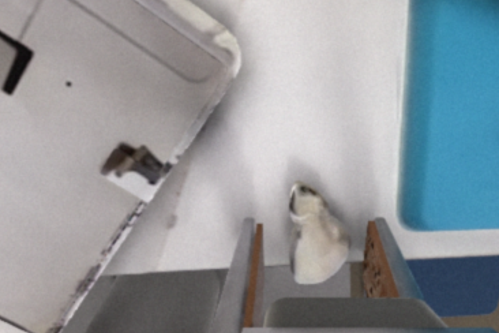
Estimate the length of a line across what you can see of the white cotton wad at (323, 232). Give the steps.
True size: about 1.9 cm
Edges: (292, 232), (347, 232)
Size in the image = 347 - 292 = 55 px
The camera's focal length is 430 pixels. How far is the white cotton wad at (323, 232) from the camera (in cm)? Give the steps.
Distance from the camera = focal length * true size / size in the image = 430 * 1.9 / 55 = 14.9 cm
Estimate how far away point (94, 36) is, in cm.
12.2
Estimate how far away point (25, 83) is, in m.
0.13
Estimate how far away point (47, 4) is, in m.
0.12
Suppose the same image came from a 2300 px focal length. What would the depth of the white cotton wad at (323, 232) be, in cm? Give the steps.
Distance from the camera = focal length * true size / size in the image = 2300 * 1.9 / 55 = 79.5 cm
